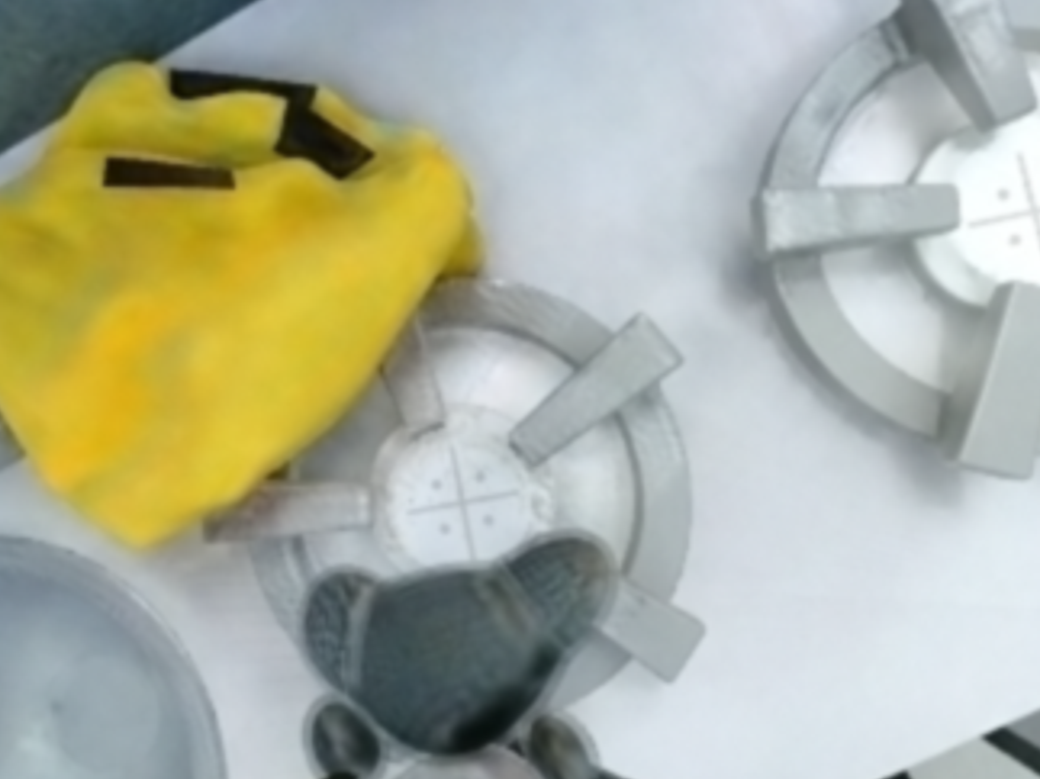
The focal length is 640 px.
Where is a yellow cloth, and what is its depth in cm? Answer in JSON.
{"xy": [204, 226], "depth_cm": 17.4}
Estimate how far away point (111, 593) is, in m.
0.204
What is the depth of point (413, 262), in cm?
15.7
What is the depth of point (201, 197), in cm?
17.5
